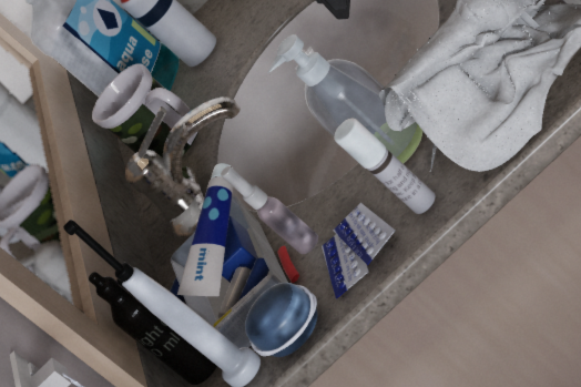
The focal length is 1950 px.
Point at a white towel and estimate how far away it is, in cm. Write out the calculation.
Pixel: (525, 43)
Edges: (440, 27), (542, 114)
Size in the image = √((542 − 440)² + (114 − 27)²) = 134 px
Actual size ≈ 13.6 cm
Depth = focal length × actual size / size in the image = 1950 × 13.6 / 134 = 197.9 cm
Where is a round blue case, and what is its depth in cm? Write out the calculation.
Pixel: (285, 334)
Edges: (252, 348), (309, 291)
Size in the image = √((309 − 252)² + (348 − 291)²) = 81 px
Actual size ≈ 8.1 cm
Depth = focal length × actual size / size in the image = 1950 × 8.1 / 81 = 195.0 cm
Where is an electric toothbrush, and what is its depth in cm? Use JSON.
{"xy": [246, 365], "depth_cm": 197.9}
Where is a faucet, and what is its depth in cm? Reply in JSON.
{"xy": [184, 203], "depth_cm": 231.0}
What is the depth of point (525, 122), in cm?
188.9
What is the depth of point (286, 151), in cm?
248.8
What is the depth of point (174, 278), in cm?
225.2
